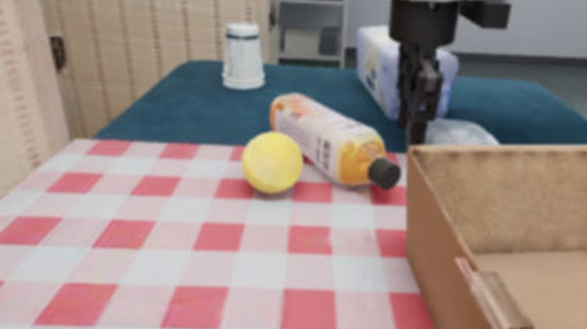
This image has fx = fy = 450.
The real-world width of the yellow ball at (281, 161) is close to 61 millimetres.
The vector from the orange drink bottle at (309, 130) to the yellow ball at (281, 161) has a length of 82 millimetres.
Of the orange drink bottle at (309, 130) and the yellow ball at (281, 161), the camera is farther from the orange drink bottle.
